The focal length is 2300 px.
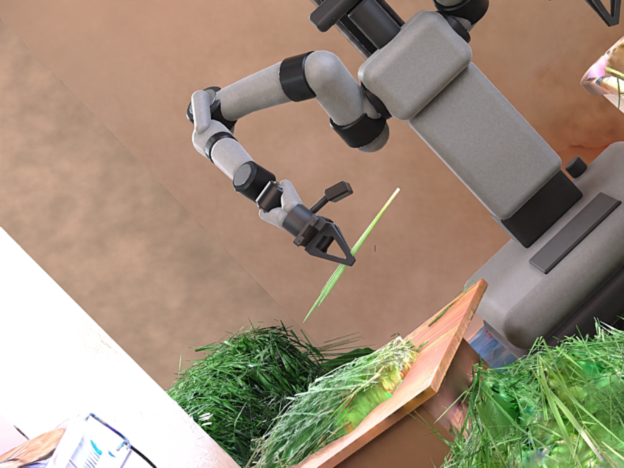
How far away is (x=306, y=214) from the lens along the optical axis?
13.707ft

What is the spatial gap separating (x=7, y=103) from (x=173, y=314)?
674 mm

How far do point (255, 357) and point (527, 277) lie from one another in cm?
61.9

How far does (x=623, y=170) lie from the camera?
452.3 cm

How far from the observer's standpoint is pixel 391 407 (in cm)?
402.0

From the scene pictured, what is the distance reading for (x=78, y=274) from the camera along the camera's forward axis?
576.4 cm

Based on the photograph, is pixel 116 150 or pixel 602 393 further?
pixel 116 150

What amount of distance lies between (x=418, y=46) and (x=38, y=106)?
1.494 m

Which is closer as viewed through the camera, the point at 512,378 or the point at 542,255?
the point at 512,378

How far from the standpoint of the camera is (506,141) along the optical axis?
4442 millimetres

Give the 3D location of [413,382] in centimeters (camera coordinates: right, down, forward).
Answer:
(17.8, 26.1, 403.6)

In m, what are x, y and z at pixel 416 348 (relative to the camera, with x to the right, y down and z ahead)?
(0.190, 0.209, 4.183)

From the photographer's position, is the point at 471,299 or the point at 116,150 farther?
the point at 116,150

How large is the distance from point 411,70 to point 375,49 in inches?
6.15

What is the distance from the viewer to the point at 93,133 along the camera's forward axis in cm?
558.1

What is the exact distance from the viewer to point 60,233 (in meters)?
5.724

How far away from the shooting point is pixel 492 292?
14.898 ft
